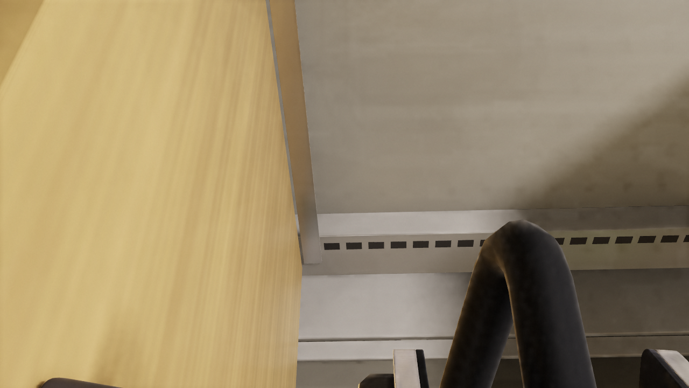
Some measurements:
Q1. Work out how far left or right the spot at (142, 71) is from the claw.
A1. Just about 11.8 centimetres to the left.

Q2. I need to point straight at the spot at (13, 44). How much left/right, how much up/down?
A2. The offset is 12.1 centimetres to the left and 7.2 centimetres up.

Q3. How far should you strafe to line up with the spot at (220, 229)?
A3. For the spot at (220, 229): 11.6 centimetres to the left.

Q4. How far must you still advance to be level with the spot at (220, 229)?
A4. Approx. 24.6 centimetres.

Q5. Identify whether the end effector should move up or down in the wrist image to point at the spot at (142, 71).
A5. Up from the camera's view.

